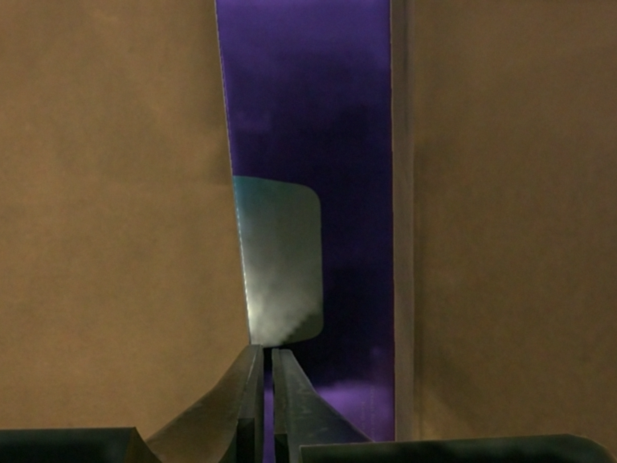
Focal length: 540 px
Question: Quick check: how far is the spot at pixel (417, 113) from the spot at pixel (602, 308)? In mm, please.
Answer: around 54 millimeters

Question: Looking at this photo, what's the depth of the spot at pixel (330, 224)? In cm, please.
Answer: around 13.5 centimeters

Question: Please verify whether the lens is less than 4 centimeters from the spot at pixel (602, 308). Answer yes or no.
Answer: no

